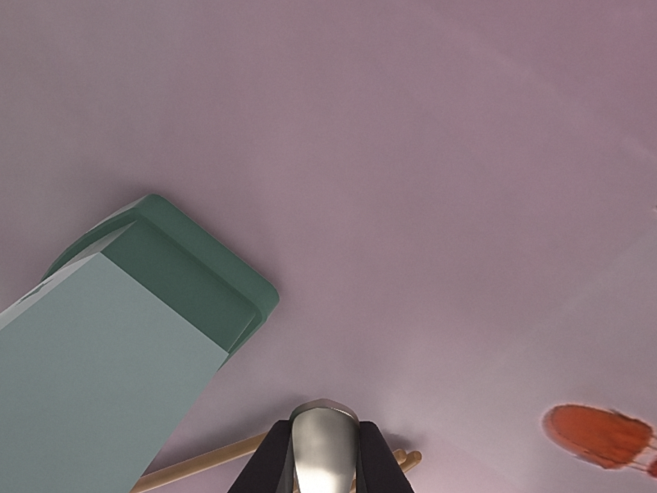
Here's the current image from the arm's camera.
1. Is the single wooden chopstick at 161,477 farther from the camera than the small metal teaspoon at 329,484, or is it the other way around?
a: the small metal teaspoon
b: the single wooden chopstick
b
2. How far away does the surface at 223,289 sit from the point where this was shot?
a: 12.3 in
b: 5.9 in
b
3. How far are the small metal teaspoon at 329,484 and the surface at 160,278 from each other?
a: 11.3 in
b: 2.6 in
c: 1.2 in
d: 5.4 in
b
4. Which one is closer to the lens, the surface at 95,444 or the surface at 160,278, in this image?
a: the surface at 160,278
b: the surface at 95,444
b
